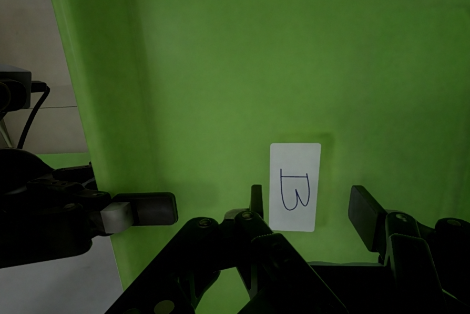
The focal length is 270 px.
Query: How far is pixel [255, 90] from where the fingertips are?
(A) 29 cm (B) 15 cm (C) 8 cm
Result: (C) 8 cm
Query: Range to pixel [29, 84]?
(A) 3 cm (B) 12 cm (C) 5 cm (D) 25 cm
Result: (D) 25 cm
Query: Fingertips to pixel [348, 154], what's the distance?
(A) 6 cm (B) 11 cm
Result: (A) 6 cm
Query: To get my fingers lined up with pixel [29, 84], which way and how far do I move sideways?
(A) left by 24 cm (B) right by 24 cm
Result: (A) left by 24 cm
